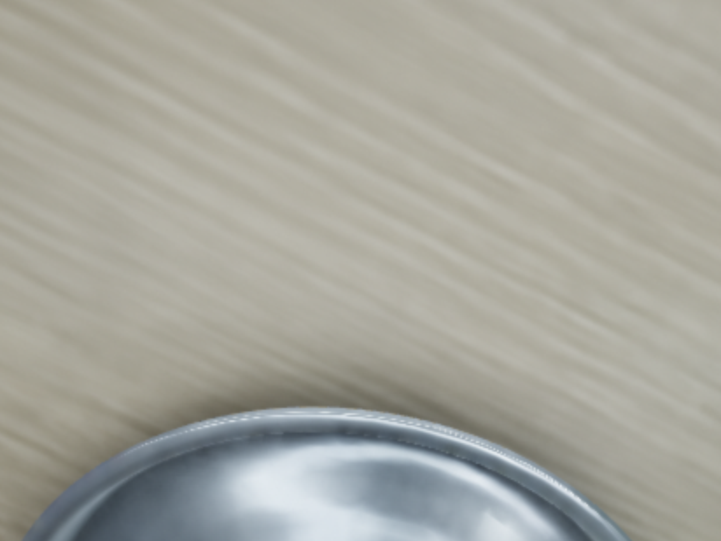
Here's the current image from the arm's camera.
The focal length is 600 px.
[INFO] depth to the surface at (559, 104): 10.7 centimeters
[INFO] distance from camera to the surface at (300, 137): 10.9 centimeters
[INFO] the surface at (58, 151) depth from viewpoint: 11.1 centimeters
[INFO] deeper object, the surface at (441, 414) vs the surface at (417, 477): the surface at (441, 414)
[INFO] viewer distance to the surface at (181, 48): 10.9 centimeters
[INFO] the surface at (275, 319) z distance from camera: 11.2 centimeters
